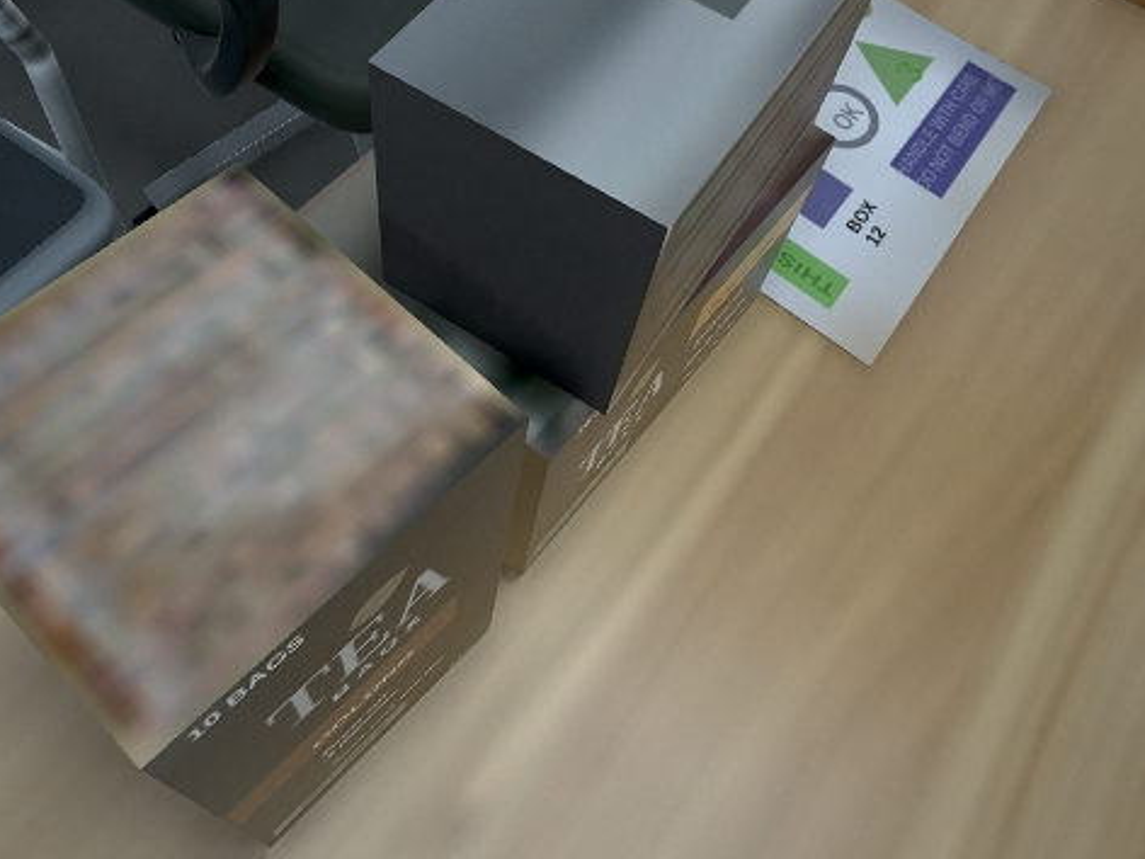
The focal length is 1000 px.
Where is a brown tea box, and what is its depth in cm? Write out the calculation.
Pixel: (137, 513)
Edges: (36, 650), (420, 322)
Span in the image = √((420 - 36)² + (650 - 322)²) = 505 px
Physical span ≈ 9.1 cm
Distance from the camera = focal length · physical span / span in the image = 1000 · 9.1 / 505 = 18.0 cm
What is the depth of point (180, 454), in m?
0.185
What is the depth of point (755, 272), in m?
0.352
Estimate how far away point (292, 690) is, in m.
0.196
